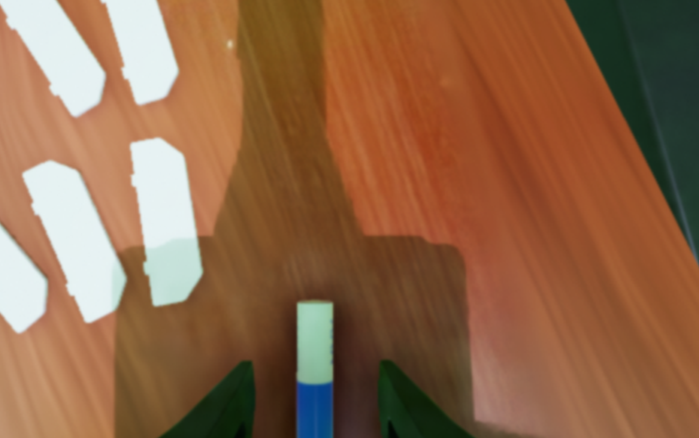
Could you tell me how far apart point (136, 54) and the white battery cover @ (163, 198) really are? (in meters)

0.048 m.

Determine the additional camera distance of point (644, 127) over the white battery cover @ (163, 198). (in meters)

0.111 m.

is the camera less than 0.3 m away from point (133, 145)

Yes.

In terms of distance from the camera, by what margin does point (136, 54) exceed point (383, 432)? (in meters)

0.025 m.

